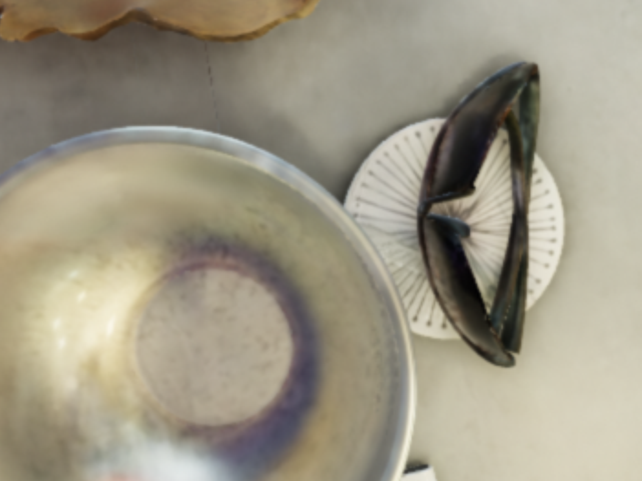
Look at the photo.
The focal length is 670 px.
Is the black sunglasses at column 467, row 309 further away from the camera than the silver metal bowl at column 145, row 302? Nope.
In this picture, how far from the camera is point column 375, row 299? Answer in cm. 27 cm.
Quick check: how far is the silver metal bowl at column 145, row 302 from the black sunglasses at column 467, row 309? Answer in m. 0.16 m.
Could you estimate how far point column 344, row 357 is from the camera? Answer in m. 0.31 m.
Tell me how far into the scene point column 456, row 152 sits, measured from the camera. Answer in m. 0.28 m.
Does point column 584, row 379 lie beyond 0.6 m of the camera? Nope.
